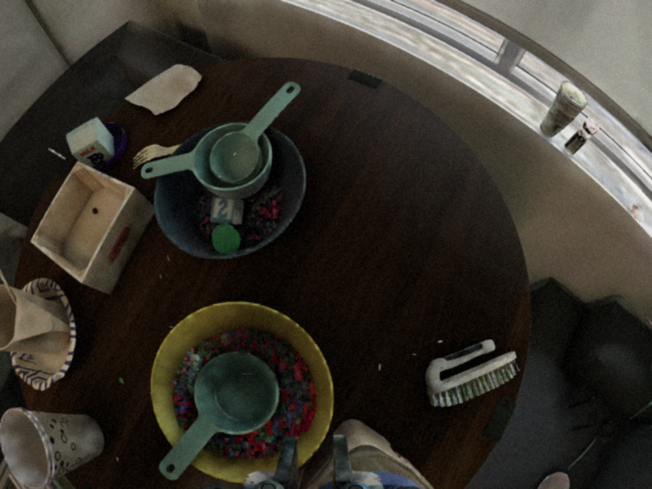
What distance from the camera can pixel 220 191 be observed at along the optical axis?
341mm

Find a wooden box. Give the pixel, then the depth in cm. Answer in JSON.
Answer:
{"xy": [103, 245], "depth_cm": 32.8}

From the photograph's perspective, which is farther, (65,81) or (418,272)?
(65,81)

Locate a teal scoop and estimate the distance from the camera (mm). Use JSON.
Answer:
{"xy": [240, 381], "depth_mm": 319}

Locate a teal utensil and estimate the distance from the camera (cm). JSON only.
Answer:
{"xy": [232, 149], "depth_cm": 39.1}

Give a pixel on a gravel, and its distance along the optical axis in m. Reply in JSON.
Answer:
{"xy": [300, 408], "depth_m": 0.298}

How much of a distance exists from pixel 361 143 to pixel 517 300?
11.65 inches

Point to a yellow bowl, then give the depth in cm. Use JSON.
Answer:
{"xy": [174, 345], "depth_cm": 29.7}

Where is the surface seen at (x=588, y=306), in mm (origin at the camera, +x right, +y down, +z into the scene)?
(1015, 238, 992)

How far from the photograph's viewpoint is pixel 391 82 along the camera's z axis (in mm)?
915

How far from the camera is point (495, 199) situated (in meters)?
0.419

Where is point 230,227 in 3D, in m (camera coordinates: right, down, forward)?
(-0.096, -0.017, 0.326)

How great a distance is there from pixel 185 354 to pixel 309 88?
0.413m

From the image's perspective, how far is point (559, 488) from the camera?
754mm

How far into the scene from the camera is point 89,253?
383 millimetres

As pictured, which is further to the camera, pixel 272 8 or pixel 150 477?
pixel 272 8

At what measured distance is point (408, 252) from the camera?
0.392 meters

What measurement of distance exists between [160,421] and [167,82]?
1.698 feet

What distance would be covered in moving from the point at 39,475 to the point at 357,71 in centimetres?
71.2

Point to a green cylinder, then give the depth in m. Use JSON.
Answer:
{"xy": [222, 238], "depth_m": 0.325}

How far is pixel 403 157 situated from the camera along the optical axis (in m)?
0.438

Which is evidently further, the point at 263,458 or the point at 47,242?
the point at 47,242

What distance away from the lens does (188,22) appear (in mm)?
1256
